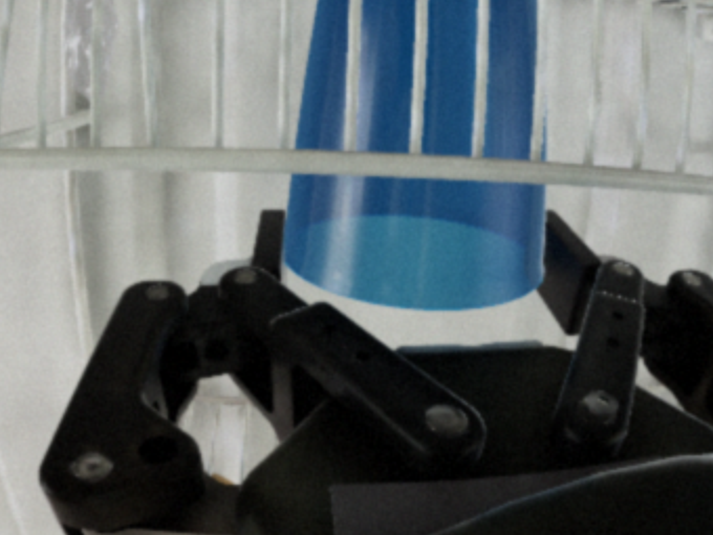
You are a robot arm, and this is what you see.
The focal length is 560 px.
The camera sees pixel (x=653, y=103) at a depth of 22.8cm.
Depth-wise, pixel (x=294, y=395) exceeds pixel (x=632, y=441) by 2.1cm.
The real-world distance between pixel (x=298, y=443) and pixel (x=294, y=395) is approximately 2.1cm.
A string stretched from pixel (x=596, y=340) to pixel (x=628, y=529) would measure 6.0cm.
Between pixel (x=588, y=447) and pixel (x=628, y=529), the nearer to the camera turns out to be pixel (x=628, y=529).
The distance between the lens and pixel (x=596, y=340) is 9.3cm.
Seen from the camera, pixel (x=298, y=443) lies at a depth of 8.0cm.
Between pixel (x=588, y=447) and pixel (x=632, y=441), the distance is 1.2cm.
